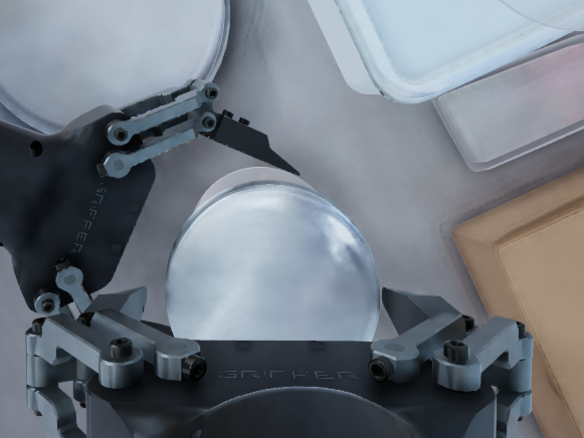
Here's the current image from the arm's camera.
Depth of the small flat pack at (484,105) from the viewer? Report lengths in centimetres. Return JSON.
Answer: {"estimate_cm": 29.1}
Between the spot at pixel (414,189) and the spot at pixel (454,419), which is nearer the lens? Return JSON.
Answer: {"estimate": "spot at pixel (454,419)"}
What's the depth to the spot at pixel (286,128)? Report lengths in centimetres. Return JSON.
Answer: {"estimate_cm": 29.8}
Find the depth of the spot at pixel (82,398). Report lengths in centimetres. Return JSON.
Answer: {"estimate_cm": 14.6}
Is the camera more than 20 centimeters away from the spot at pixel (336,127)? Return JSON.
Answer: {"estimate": true}
